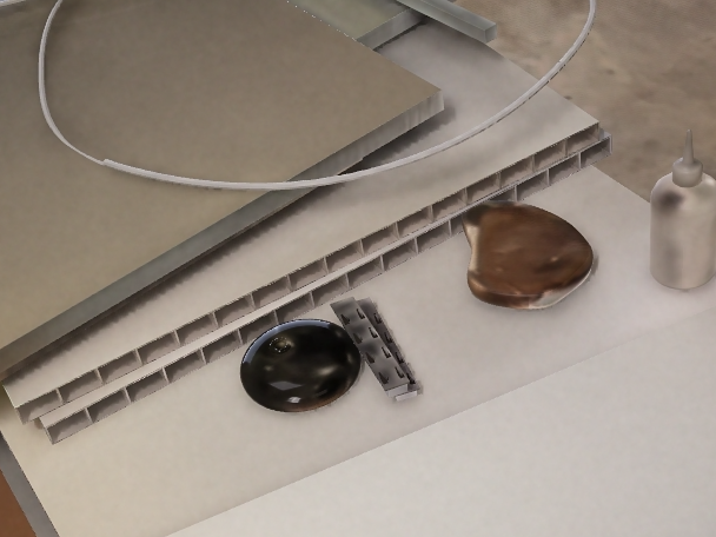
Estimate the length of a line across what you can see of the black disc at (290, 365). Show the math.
Actual size: about 8.5 cm
Edge pixels: (240, 365), (361, 365)
Size in pixels = 361 - 240 = 121 px
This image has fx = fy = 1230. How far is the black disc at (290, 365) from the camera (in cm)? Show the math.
Depth = focal length * actual size / size in pixels = 1230 * 8.5 / 121 = 86.4 cm
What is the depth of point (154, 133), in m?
0.977
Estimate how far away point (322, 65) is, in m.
1.003
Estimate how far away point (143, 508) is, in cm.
80.2
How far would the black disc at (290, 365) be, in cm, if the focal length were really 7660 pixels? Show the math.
Depth = focal length * actual size / size in pixels = 7660 * 8.5 / 121 = 538.1 cm
